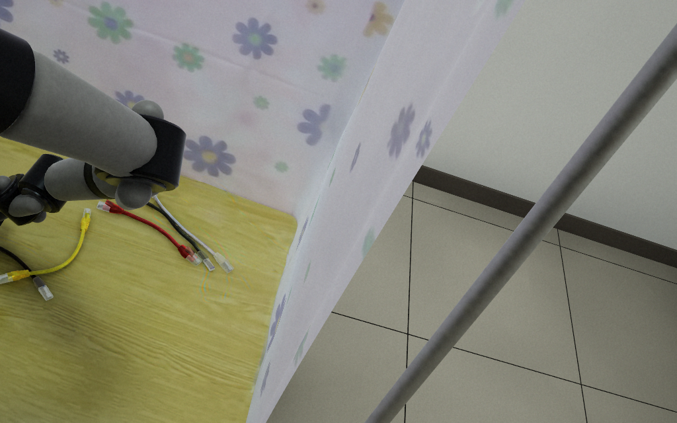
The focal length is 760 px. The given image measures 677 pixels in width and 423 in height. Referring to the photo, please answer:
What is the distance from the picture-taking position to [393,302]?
2.387m

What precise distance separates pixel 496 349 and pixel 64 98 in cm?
197.5

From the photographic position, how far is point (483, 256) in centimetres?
266.7

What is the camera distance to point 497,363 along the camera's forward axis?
7.767 ft

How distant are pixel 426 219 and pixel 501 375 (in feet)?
2.057

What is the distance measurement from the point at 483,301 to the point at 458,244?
208.8cm

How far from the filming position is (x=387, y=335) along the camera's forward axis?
90.29 inches

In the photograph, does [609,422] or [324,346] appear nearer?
[324,346]

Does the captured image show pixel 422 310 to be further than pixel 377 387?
Yes

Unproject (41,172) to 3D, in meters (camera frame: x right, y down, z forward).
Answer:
(-0.392, -0.051, 1.001)

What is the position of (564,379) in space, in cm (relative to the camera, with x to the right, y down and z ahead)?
(71.9, 53.4, 241.8)

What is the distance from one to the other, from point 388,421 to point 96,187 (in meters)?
0.434

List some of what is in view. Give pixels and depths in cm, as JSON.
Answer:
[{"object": "yellow network cable", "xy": [41, 272], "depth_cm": 117.5}]

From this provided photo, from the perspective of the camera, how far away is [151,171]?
2.530ft

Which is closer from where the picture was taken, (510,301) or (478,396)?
(478,396)

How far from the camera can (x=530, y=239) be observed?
547 mm

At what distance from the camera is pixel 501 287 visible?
0.590 m

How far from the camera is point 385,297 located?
238.8cm
